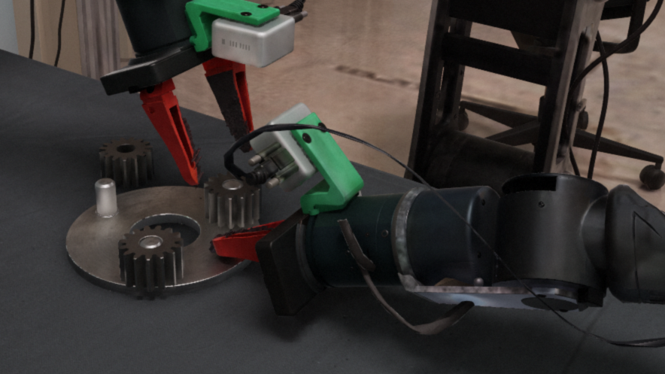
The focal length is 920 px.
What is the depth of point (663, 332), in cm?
59.8
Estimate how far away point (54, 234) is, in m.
0.671
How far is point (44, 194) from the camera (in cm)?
72.3
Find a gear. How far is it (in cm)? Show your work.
Pixel: (236, 204)
Opposite edges: (204, 200), (261, 200)
Size in the image = 261 − 204 = 57 px
Actual size ≈ 4.2 cm
Distance = focal length × actual size / size in the image = 920 × 4.2 / 57 = 67.8 cm
